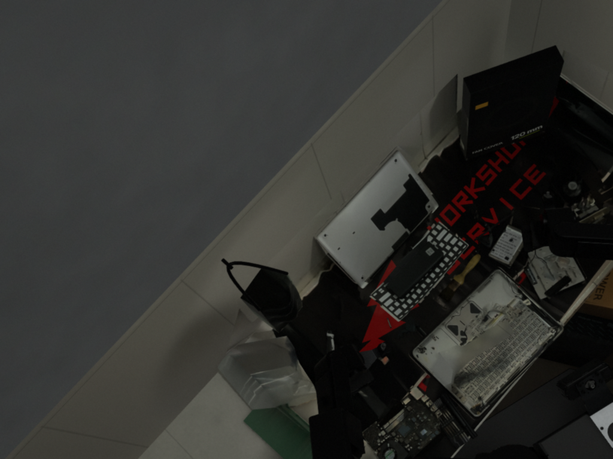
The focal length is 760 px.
Input: the clear plastic bag, width
Tell me briefly.
Output: Maybe 19cm.
Input: Before I pick it up, is the silver laptop chassis wider than 60cm? Yes or no?
Output: No
Input: camera to the silver laptop chassis distance pls
Tell me briefly.
Output: Maybe 200cm.
Input: how long is the silver laptop bottom cover at pixel (354, 248) actually, not in the image
Answer in a sentence.
Output: It measures roughly 33cm.
